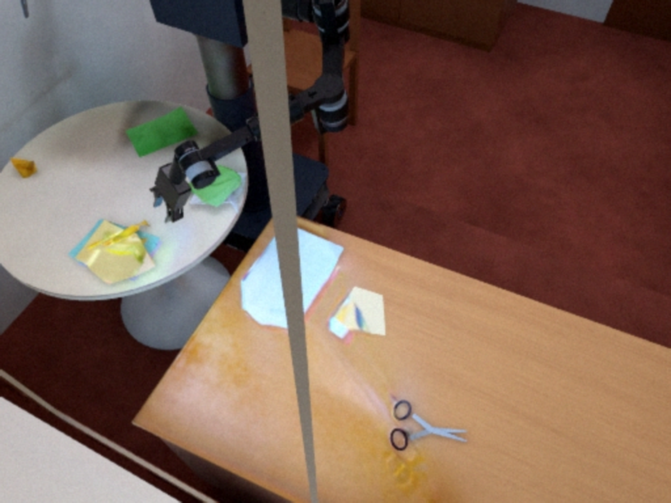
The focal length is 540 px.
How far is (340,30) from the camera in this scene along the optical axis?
142.2 cm

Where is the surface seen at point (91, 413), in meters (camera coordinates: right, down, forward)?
(-0.931, 0.616, 2.051)

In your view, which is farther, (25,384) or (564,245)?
(564,245)

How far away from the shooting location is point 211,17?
1500 millimetres

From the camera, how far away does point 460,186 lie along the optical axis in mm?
2666

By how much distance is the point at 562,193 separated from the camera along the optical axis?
103.71 inches

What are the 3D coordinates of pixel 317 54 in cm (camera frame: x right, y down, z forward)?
(-8.3, -92.7, 253.1)

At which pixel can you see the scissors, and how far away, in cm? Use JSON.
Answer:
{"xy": [444, 432], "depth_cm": 129.3}

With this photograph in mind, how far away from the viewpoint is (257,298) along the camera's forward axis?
1.505 metres

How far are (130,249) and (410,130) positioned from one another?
5.862 feet

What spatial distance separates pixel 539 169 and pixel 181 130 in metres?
1.787

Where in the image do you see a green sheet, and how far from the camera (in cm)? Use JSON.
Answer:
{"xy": [146, 134], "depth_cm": 184.0}

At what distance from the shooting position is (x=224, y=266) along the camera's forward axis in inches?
95.19

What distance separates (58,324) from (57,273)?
85.9 centimetres

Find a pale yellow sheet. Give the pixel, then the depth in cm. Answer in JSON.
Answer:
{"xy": [123, 266], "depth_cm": 153.4}

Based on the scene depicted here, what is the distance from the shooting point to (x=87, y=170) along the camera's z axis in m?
1.752

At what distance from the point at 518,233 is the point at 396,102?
1044 millimetres

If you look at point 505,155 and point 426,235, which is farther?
point 505,155

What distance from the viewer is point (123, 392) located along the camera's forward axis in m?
2.096

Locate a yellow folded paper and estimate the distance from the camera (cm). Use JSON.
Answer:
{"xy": [22, 168], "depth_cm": 173.7}
